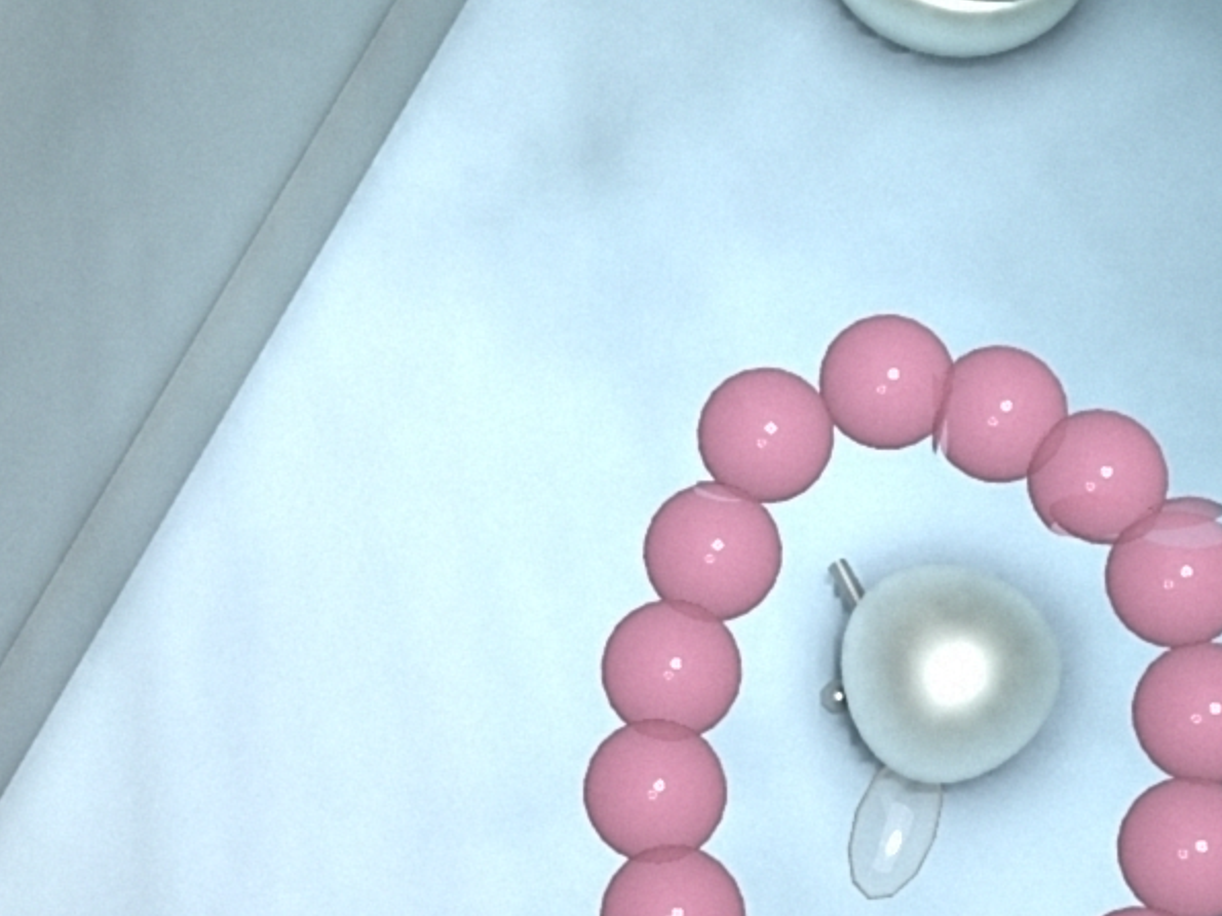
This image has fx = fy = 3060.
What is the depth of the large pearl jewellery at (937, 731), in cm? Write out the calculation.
Actual span: about 2.4 cm
Edges: (931, 846), (947, 565)
Span in pixels = sqrt((947 - 931)^2 + (846 - 565)^2) = 281 px
Depth = focal length * actual span / span in pixels = 3060 * 2.4 / 281 = 26.1 cm
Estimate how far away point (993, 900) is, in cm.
26.1
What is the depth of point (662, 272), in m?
0.29
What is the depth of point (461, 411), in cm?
28.3
